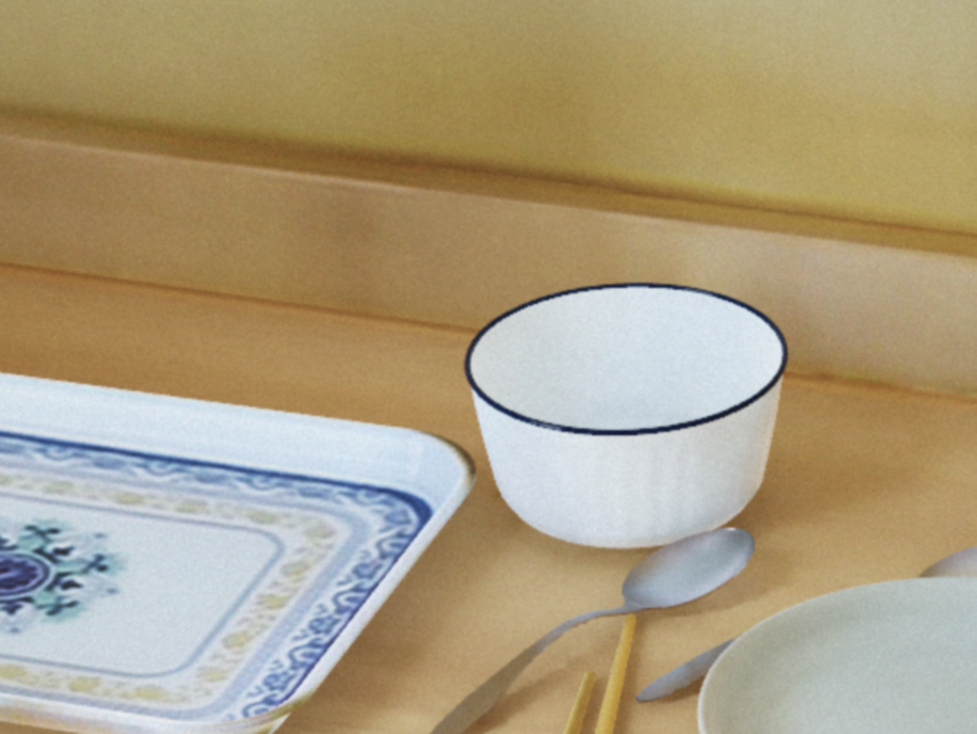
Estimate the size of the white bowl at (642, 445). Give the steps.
Real size ~ 10.7 cm
Edges: (478, 414), (776, 414)
Size in pixels = 776 - 478 = 298 px
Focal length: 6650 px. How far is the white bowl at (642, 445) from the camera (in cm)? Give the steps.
Distance = focal length * real size / size in pixels = 6650 * 10.7 / 298 = 238.8 cm
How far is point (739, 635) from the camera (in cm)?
231.7
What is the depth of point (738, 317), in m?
2.432
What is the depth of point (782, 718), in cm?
225.0
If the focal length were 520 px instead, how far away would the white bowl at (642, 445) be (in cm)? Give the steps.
Distance = focal length * real size / size in pixels = 520 * 10.7 / 298 = 18.7 cm
